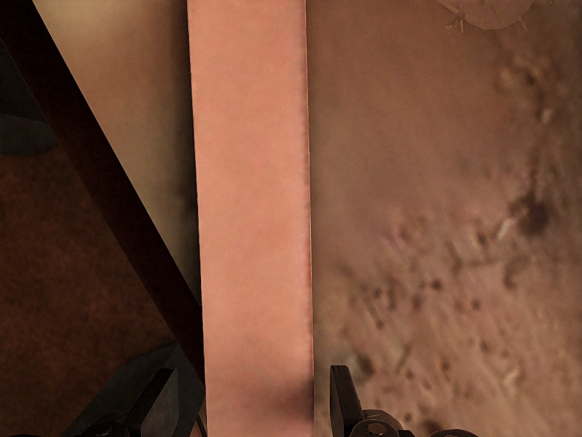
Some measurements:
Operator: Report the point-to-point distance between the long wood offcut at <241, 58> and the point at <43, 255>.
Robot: around 91.1 centimetres
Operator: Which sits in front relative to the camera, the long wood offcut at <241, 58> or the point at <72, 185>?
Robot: the long wood offcut at <241, 58>
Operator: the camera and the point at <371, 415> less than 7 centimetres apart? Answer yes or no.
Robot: no
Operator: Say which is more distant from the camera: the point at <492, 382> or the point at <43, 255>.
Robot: the point at <43, 255>
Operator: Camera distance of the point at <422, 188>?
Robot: around 15.5 centimetres
